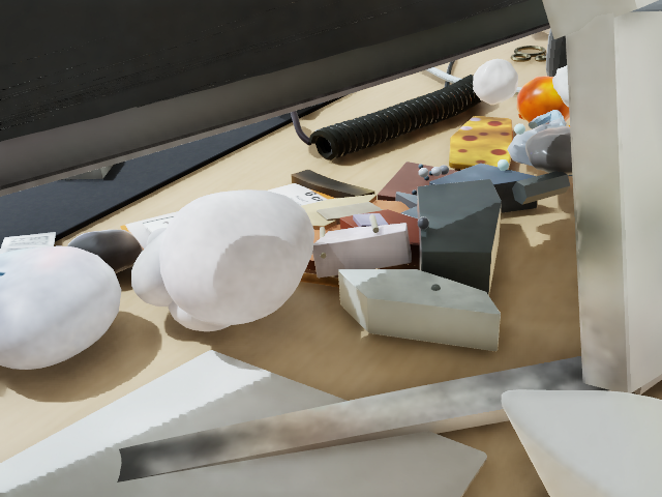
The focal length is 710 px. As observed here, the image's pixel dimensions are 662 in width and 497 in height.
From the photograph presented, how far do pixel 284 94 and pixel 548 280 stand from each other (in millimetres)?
148

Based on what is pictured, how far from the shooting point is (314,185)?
1.362 feet

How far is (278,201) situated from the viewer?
29.7 cm

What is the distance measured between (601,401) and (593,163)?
7.7 cm

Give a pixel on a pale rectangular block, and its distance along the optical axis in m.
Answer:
[373,254], 0.322 m

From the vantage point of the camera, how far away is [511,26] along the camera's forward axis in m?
0.343

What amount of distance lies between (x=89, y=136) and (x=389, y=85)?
38.6cm

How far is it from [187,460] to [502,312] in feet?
0.480

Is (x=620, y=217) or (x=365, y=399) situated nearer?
(x=620, y=217)

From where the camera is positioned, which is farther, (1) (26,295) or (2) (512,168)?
(2) (512,168)

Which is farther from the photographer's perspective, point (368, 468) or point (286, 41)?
point (286, 41)

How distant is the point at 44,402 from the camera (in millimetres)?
273

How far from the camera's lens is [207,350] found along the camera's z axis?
11.60 inches

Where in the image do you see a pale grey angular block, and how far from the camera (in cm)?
(395, 309), 28.7 cm

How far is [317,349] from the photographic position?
0.955 feet

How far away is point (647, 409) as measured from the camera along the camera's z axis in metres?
0.198

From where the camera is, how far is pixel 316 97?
0.280 meters

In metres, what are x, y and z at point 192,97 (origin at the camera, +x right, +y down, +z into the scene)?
(-0.049, -0.053, 0.250)

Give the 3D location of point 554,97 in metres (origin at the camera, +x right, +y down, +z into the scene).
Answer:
(0.140, -0.094, 0.445)
